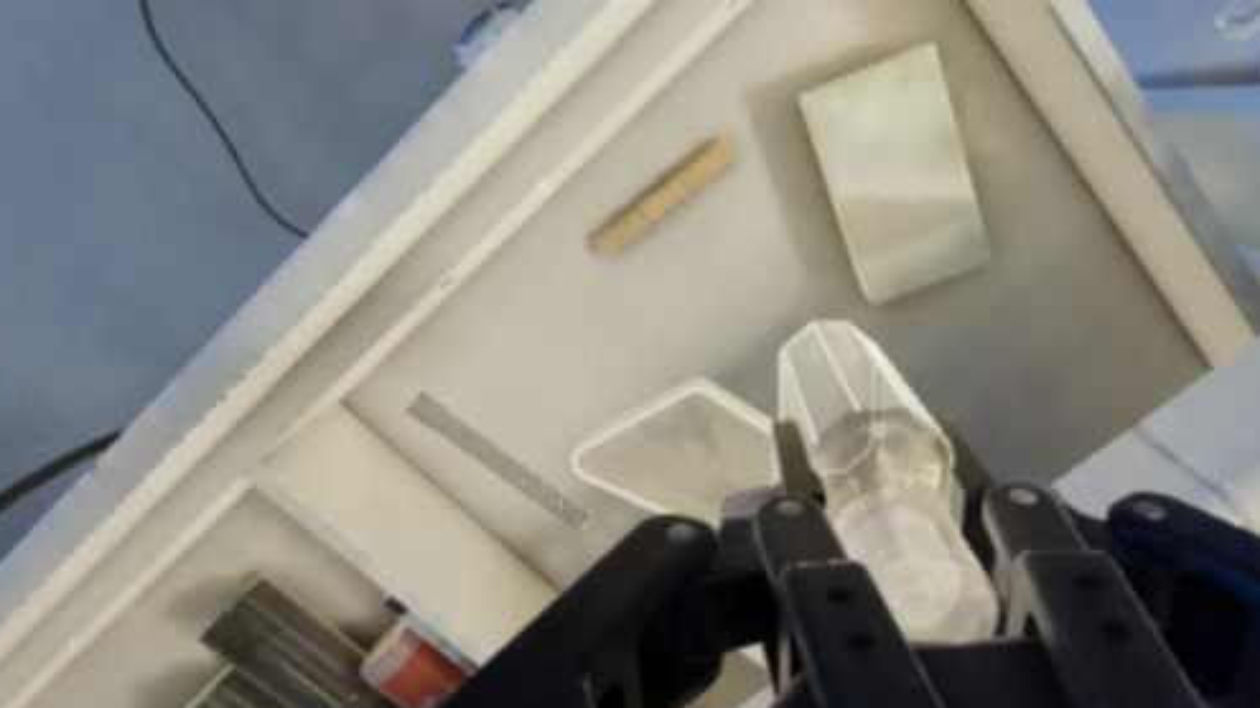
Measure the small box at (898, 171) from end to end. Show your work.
Actual span ≈ 9.4 cm
Opposite edges: (866, 69), (934, 282)
Span in the image = sqrt((934 - 866)^2 + (282 - 69)^2) = 224 px
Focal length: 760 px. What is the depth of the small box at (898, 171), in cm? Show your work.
Distance from the camera = focal length * actual span / span in the image = 760 * 9.4 / 224 = 31.9 cm
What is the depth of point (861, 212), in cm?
33.0
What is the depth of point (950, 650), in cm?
9.7
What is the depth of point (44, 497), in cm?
123.1
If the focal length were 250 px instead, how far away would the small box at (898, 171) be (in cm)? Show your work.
Distance from the camera = focal length * actual span / span in the image = 250 * 9.4 / 224 = 10.5 cm
